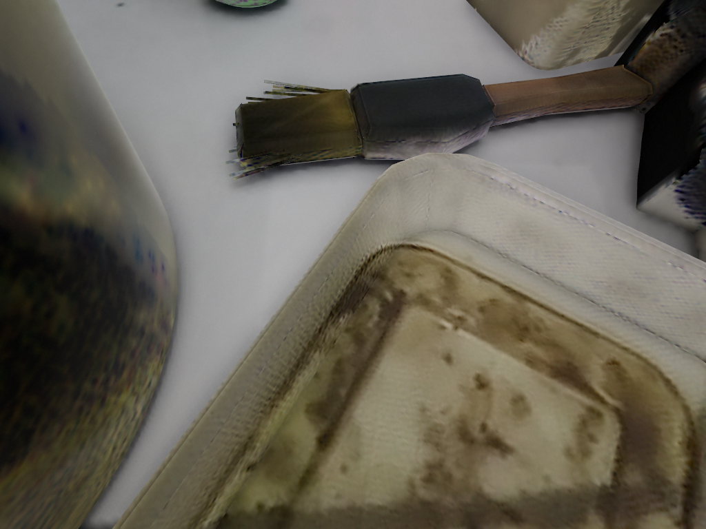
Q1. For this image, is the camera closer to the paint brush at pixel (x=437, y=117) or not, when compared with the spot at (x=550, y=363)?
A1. No

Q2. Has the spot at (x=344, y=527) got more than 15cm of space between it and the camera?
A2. No

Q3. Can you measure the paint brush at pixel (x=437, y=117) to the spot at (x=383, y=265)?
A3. approx 5.4cm

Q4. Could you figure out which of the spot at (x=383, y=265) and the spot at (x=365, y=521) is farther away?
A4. Probably the spot at (x=383, y=265).

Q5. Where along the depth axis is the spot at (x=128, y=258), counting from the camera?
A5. Approximately 6.8cm.

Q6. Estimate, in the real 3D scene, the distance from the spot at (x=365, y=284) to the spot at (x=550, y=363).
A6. Close to 5.3cm.

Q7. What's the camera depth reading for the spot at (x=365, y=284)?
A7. Depth: 9.7cm.

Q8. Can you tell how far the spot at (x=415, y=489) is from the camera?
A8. Somewhere near 8.0cm.

